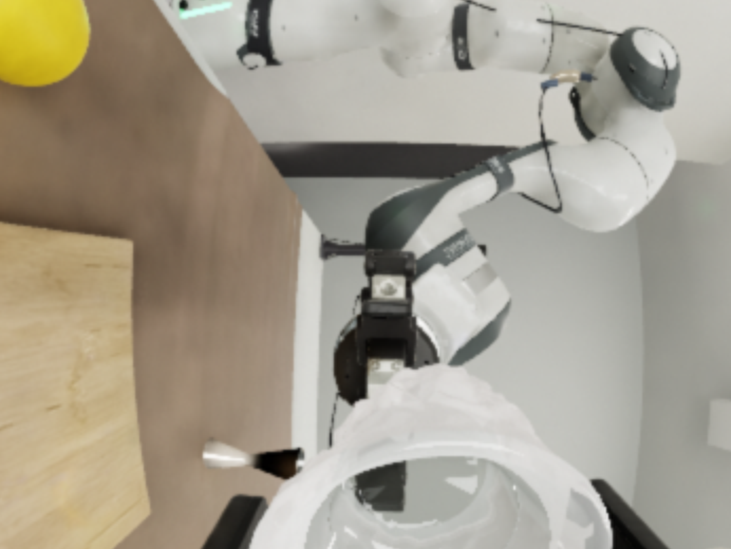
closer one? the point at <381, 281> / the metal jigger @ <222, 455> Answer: point at <381, 281>
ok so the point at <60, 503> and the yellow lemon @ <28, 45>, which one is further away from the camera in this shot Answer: point at <60, 503>
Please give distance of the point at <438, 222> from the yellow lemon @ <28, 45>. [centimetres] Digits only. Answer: 36
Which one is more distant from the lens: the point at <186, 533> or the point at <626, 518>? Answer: point at <186, 533>
